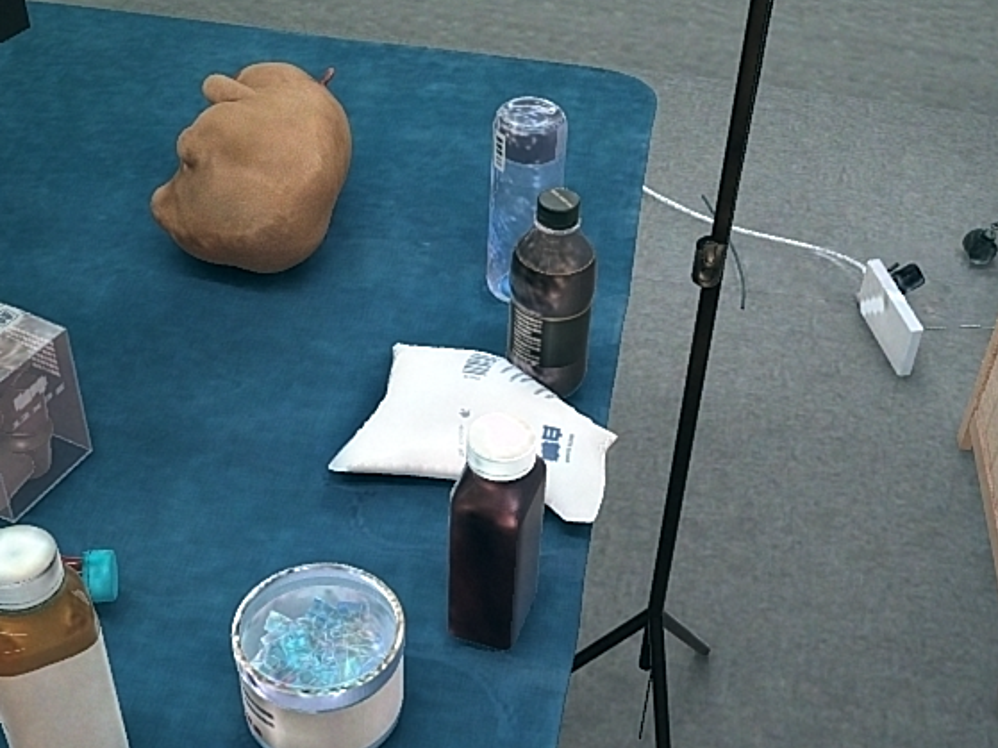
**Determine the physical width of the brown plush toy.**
0.13 metres

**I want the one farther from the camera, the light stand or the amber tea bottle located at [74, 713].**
the light stand

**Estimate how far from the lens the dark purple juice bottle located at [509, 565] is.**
0.85 metres

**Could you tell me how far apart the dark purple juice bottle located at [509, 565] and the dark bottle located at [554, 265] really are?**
0.25 metres

